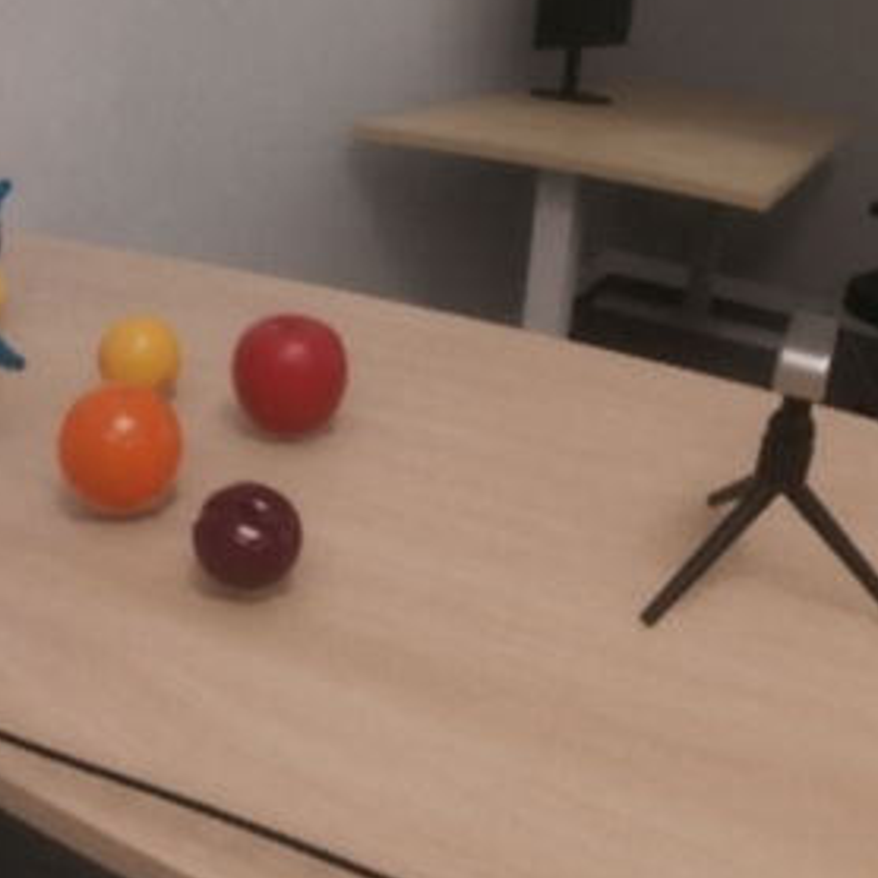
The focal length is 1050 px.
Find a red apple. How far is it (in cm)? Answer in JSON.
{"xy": [276, 386], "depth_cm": 62.4}
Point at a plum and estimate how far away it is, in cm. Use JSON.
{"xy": [254, 519], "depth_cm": 48.9}
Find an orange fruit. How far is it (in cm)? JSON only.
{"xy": [131, 440], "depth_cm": 52.5}
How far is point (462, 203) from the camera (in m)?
2.39
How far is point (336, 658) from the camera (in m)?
0.48
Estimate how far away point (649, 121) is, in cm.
213.4
